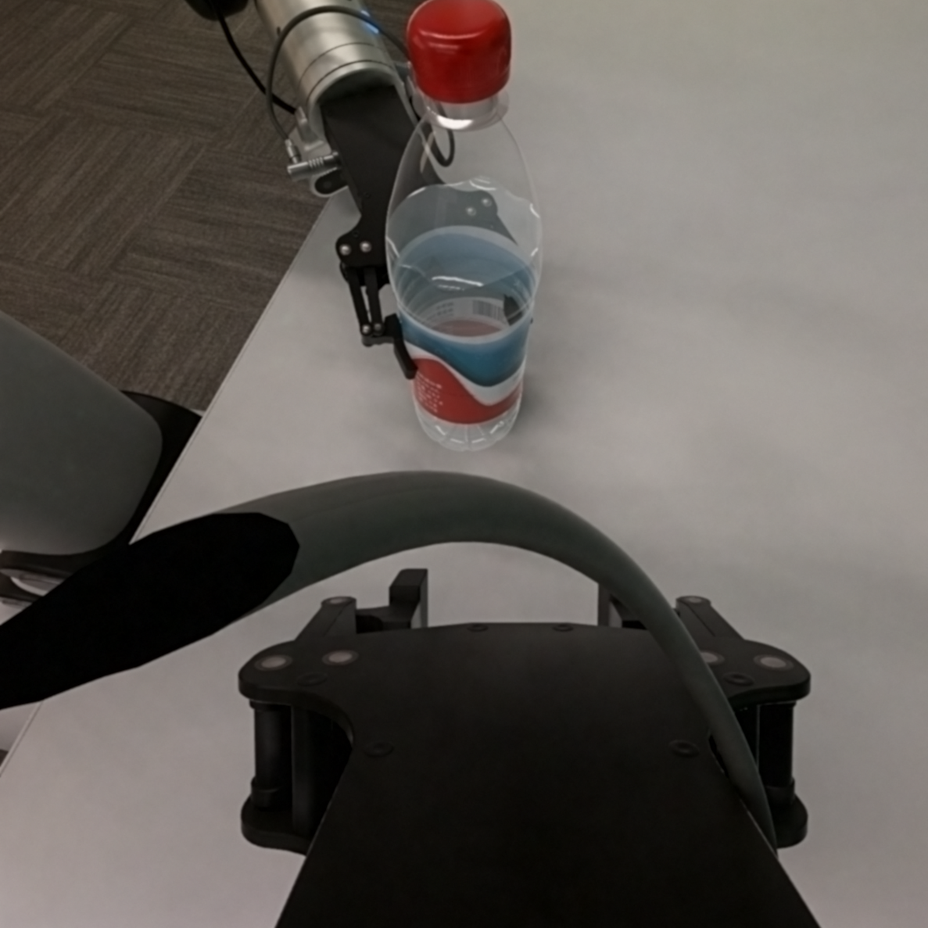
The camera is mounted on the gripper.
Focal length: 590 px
(1) What's the lateral misalignment of the clear water bottle @ x=465, y=306 relative to the jaws, in cm? Round it.
Solution: left 2 cm
(2) What lateral correction lines the TCP up with the surface at x=191, y=503, in cm? Round it.
Solution: left 19 cm
(3) Is the surface at x=70, y=754 less than 11 cm from where the fingers end?
Solution: no
(4) distance gripper fingertips→the surface at x=861, y=719, in cm? Round it.
Solution: approximately 25 cm
(5) Say whether I should move up or down, in my camera's view, to point at the clear water bottle @ x=465, y=306.
Solution: up
